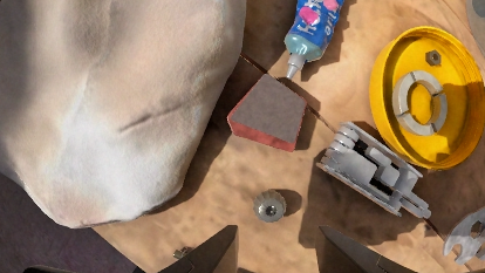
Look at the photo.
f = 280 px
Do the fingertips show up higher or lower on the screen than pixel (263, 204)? Lower.
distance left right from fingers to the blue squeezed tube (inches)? Right 0.9 inches.
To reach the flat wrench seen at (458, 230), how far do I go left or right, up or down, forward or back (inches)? Right 5.6 inches; down 1.3 inches; forward 2.1 inches.
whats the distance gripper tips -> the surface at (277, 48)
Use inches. 4.2 inches.
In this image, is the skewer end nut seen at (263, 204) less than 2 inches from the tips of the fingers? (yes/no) Yes.
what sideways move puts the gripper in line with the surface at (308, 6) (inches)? Right 0.8 inches.
